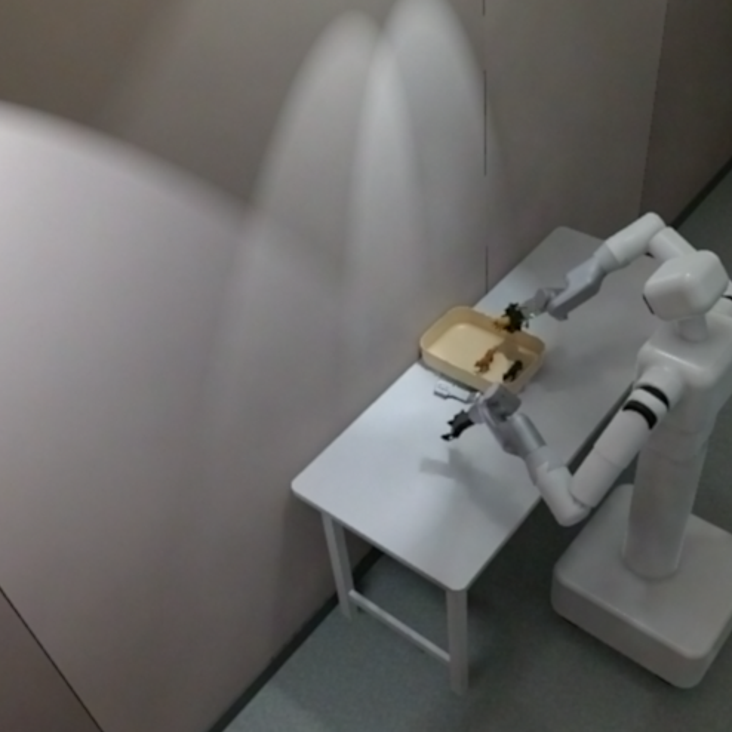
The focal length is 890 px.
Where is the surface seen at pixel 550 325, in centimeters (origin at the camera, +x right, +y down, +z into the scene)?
(60.7, -13.4, 294.1)

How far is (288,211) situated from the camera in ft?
6.927

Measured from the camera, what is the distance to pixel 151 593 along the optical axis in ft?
7.428

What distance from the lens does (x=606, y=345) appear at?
2.847 m

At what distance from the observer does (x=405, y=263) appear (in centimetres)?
260.5

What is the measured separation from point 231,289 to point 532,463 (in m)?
0.845

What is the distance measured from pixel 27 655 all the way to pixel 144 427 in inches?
22.68

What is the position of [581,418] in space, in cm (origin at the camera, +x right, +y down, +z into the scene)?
(63.8, 15.6, 263.7)

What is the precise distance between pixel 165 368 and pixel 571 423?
1.242 meters

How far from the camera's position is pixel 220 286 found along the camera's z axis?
6.650 ft

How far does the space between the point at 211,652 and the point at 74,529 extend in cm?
81.7

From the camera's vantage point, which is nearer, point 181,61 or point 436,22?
point 181,61

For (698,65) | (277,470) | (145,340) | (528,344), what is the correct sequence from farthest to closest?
(698,65)
(528,344)
(277,470)
(145,340)

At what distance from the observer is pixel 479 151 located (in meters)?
2.690

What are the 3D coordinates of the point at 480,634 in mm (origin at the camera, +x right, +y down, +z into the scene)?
(385, 901, 2968)

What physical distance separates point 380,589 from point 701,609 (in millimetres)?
1068

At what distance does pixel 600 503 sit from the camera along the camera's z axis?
10.855ft

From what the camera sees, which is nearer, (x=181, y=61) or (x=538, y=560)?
(x=181, y=61)

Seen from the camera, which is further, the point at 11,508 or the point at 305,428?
the point at 305,428

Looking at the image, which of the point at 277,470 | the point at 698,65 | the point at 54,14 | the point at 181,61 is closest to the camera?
the point at 54,14

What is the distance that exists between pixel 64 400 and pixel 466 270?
1.503 metres

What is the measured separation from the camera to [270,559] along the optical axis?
8.703 ft

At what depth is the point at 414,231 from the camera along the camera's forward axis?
2.577m
